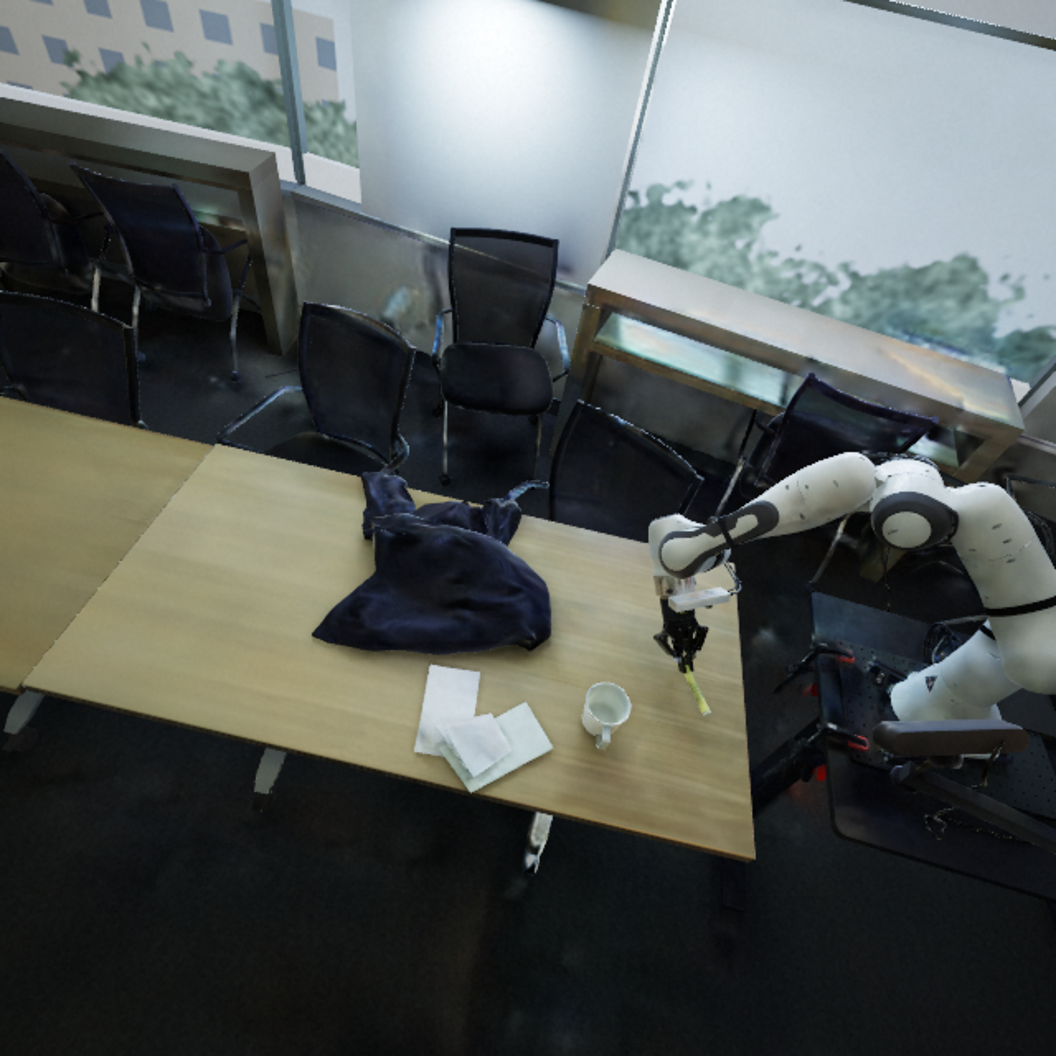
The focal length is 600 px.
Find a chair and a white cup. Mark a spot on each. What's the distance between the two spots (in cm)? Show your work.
Chair: pixel (502, 381), depth ≈ 251.0 cm
White cup: pixel (598, 710), depth ≈ 132.0 cm
Difference in the image plane ≈ 104.9 cm
Depth difference = 251.0 − 132.0 = 119.0 cm
Distance = √(difference in the image plane² + depth difference²) = √(104.9² + 119.0²) = 158.6 cm
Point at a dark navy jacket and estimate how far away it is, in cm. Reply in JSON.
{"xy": [423, 560], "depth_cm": 146.4}
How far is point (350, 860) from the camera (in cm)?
170.8
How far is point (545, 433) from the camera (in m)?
3.102
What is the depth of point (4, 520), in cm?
143.0
